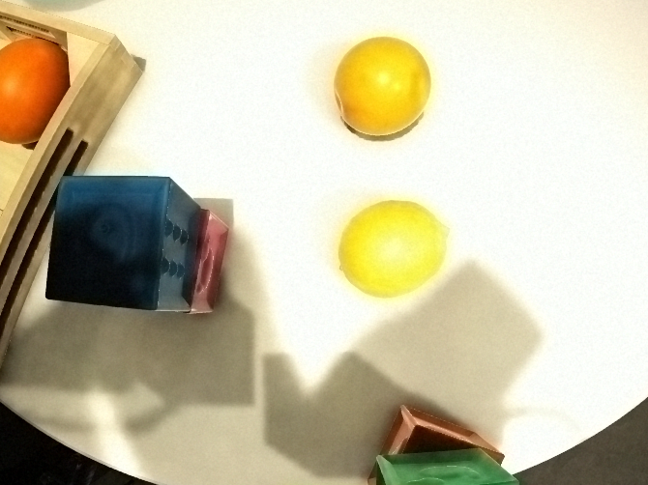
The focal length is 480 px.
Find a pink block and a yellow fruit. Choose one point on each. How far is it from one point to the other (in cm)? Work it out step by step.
Pink block: pixel (213, 248), depth ≈ 27.1 cm
Yellow fruit: pixel (368, 71), depth ≈ 24.7 cm
Gap across the image ≈ 13.2 cm
Depth gap = 27.1 − 24.7 = 2.4 cm
Total distance = √(gap across the image² + depth gap²) = √(13.2² + 2.4²) = 13.4 cm
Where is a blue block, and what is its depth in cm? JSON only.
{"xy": [145, 237], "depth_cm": 18.3}
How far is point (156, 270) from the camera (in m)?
0.178
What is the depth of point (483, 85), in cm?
30.5
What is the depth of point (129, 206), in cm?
18.4
